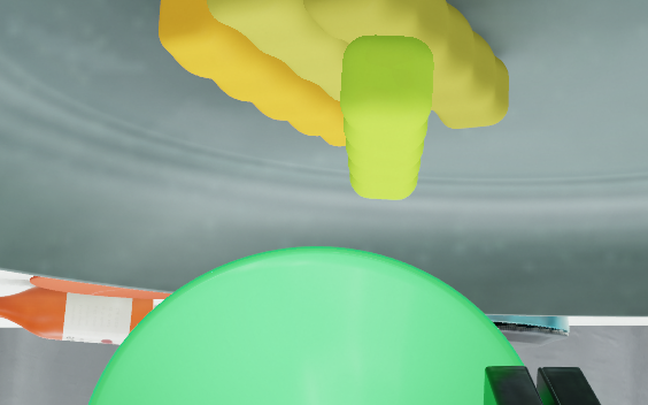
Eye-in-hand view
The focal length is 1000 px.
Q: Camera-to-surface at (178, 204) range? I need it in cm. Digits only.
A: 24.9
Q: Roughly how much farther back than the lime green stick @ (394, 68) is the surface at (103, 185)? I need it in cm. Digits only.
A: 11.3
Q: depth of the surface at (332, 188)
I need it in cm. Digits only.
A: 25.6
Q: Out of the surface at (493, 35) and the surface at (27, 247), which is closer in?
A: surface at (493, 35)
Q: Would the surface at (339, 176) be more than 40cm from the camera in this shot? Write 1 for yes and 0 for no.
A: 0
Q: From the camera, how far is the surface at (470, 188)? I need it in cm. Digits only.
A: 25.5
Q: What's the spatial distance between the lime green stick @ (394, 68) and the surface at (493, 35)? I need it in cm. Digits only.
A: 3.8
